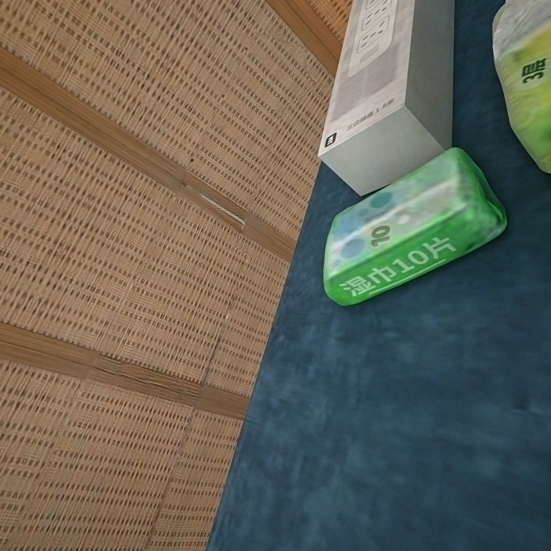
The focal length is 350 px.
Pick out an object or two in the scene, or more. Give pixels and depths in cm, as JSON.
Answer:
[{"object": "small green wipes pack", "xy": [393, 235], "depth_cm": 22.2}]

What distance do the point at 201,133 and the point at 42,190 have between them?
38.0cm

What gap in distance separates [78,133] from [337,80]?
67.5 centimetres

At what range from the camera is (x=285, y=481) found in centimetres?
24.3

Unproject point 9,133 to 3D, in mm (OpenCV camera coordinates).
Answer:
(-532, -283, 694)

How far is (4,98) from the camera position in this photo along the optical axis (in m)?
0.689

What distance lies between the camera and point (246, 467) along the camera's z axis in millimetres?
277

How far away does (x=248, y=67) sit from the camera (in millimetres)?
855

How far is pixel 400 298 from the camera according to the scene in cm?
23.6

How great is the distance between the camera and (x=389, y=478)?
192mm

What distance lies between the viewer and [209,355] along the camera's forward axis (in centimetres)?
95.3

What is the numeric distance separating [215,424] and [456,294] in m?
0.902

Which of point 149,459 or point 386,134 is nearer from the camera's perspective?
point 386,134

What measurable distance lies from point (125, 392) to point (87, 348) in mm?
141

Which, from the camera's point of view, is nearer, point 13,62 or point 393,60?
point 393,60

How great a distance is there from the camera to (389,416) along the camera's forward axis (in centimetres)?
20.7

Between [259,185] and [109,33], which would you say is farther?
[259,185]

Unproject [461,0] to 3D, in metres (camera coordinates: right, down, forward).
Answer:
(0.175, -0.260, 0.328)
